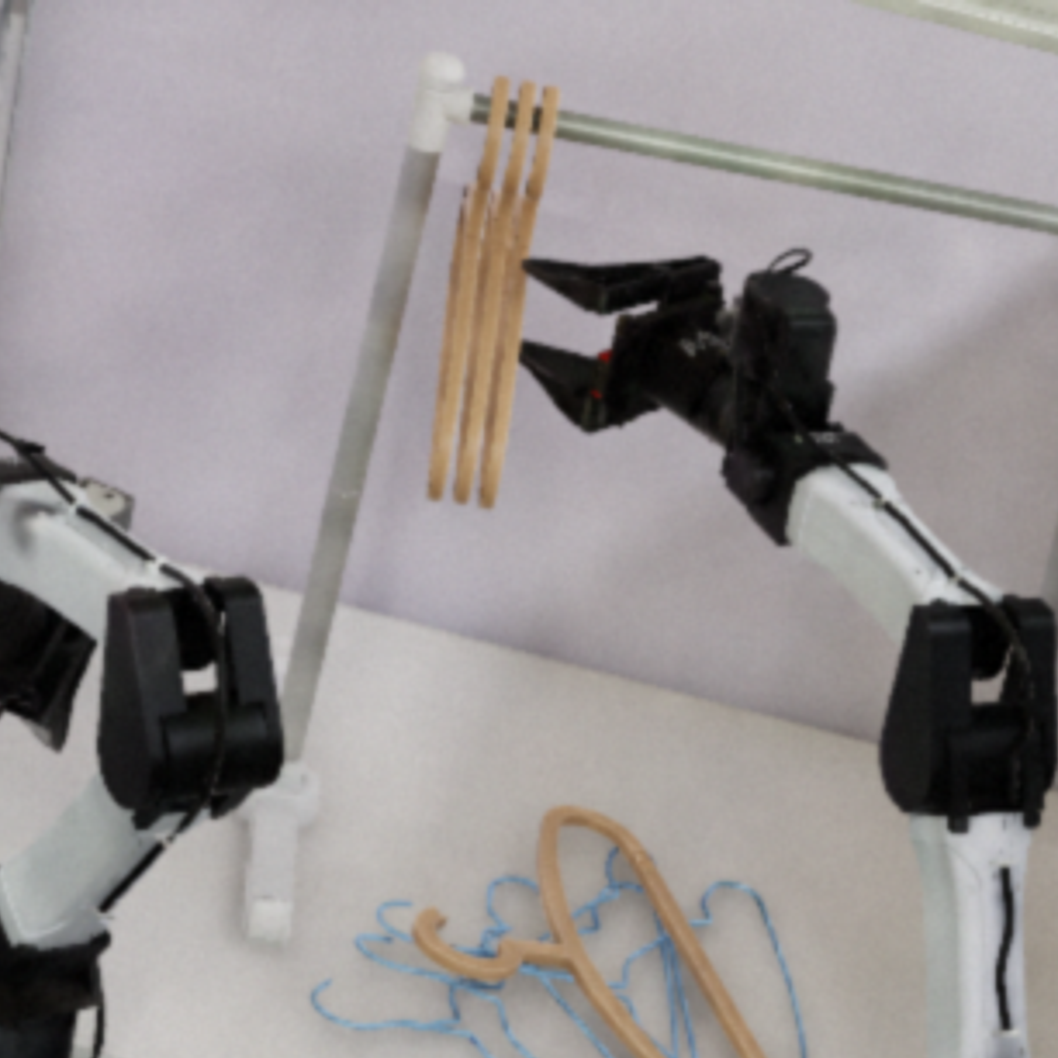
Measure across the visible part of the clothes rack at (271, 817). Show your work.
Actual size ~ 60.1 cm
Edge pixels: (245, 943), (461, 62)
Size in the image = sqrt((461 - 245)**2 + (943 - 62)**2) = 907 px
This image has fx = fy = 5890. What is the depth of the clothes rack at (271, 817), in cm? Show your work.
Depth = focal length * actual size / size in the image = 5890 * 60.1 / 907 = 390.3 cm
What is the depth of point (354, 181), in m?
4.238
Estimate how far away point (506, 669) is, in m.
4.357
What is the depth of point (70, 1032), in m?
3.662
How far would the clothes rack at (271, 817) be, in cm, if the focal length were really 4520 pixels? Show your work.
Depth = focal length * actual size / size in the image = 4520 * 60.1 / 907 = 299.5 cm
